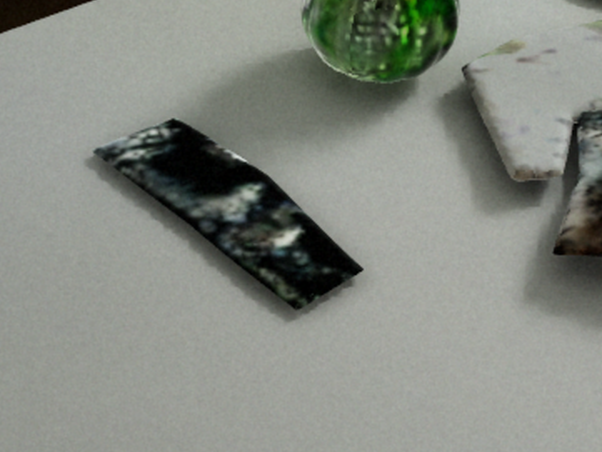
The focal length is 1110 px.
Seen from the camera, of the green ball @ (394, 37) and the flat strip @ (267, 251) the further one is the green ball.
Comparing the spot at (192, 277) and the whitish flat slab @ (559, 67), the smaller distance from the camera belongs to the spot at (192, 277).
The image puts the spot at (572, 167) at a depth of 16.2 in.
The distance from the camera to the spot at (85, 180) exceeds that to the spot at (227, 422) by 3.4 in.
Out of the spot at (252, 19) and the spot at (384, 357), closest to the camera is the spot at (384, 357).
The depth at the spot at (255, 316) is 13.7 in.
